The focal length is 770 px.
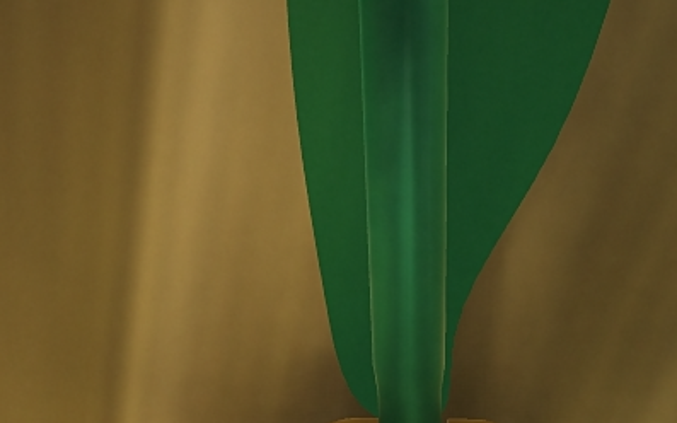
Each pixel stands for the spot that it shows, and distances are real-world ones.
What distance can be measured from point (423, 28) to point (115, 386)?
8.2cm

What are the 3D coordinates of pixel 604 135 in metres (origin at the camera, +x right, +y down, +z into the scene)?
(0.033, -0.010, 0.093)

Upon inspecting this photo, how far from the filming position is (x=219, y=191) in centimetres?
10.3

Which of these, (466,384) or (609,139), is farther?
(466,384)

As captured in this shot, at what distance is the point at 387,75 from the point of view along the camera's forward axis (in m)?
0.065

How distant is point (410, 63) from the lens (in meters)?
0.064

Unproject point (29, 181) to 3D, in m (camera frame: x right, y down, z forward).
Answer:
(-0.040, -0.004, 0.105)

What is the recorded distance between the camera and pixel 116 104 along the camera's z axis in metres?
0.098

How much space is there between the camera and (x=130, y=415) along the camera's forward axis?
0.123m

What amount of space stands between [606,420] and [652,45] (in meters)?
0.059

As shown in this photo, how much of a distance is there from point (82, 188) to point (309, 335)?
0.037 meters

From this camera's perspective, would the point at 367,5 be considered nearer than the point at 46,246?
Yes

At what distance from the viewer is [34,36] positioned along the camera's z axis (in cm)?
9.5

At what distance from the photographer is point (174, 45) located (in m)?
0.094

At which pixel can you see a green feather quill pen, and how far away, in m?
[406,108], 0.066 m

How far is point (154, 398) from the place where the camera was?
4.77 inches
